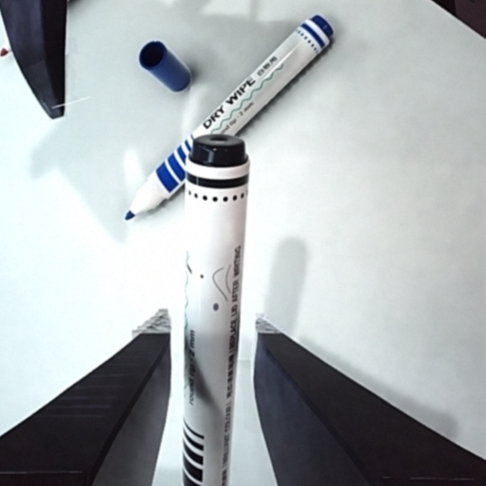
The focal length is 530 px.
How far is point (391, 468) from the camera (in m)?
0.076
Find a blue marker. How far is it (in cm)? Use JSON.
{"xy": [263, 90], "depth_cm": 24.9}
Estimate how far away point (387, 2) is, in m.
0.248
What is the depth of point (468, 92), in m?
0.227
